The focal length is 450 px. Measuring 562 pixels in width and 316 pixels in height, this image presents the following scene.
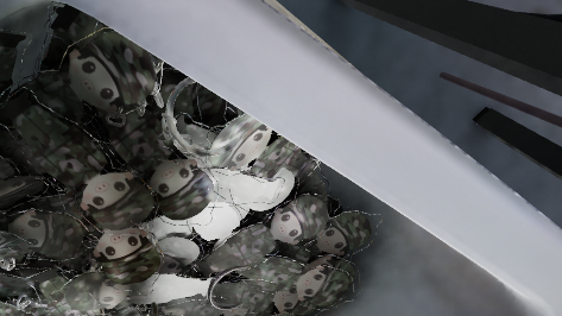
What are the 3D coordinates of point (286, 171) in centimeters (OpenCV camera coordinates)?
(0.0, 0.5, 16.5)

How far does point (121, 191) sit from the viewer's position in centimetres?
13.4

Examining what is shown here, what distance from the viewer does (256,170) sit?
6.04 inches

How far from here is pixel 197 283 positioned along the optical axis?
0.18m

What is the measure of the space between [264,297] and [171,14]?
14.9 centimetres

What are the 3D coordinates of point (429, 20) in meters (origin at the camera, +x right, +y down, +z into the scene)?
(0.165, -0.162, 0.581)

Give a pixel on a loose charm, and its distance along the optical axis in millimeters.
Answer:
(69, 164), 122 millimeters

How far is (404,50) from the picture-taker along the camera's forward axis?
100.4 centimetres

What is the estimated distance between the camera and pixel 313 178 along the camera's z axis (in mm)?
182

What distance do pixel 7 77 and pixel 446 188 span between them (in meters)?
0.12

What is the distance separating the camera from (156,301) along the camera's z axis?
17.2cm

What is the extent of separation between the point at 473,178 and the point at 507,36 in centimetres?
40.3

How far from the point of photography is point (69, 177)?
0.408ft

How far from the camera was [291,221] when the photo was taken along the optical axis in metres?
0.18
